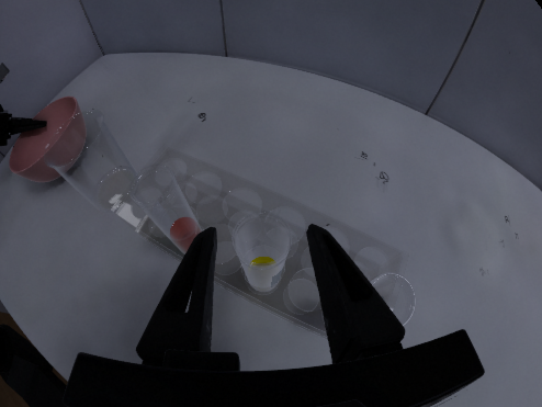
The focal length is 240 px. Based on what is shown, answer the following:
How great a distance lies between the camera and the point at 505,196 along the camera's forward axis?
11.67 inches

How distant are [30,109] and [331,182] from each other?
0.672 metres

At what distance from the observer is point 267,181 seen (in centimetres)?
28.4

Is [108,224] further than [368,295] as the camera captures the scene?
Yes

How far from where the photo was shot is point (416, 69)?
1.034ft

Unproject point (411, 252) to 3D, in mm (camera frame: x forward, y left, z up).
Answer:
(247, -164, -55)

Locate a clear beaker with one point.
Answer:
[79,156]

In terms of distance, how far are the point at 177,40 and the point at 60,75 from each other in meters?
0.325

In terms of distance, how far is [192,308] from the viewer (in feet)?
0.228

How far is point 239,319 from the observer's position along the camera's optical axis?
21.0 centimetres

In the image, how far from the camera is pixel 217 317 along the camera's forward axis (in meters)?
0.210

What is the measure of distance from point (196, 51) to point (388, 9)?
0.381 meters

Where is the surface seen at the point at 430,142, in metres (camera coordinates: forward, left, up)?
(0.337, -0.264, 0.103)

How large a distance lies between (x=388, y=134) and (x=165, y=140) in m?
0.329

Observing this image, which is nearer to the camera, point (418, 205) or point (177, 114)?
point (418, 205)

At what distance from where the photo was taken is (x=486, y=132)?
32.7 centimetres

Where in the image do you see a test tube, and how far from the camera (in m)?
(273, 234), 0.149 m

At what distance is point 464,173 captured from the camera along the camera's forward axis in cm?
31.1

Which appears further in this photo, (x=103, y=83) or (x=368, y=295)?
(x=103, y=83)
